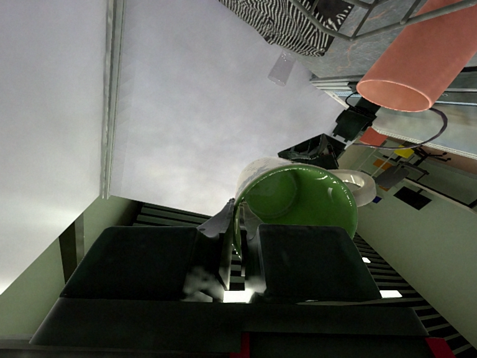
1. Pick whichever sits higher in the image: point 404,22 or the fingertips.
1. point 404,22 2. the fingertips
1
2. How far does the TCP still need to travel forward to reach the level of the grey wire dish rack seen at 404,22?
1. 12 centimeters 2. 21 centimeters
1
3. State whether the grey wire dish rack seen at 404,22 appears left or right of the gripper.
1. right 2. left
1
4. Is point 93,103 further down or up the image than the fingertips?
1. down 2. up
2
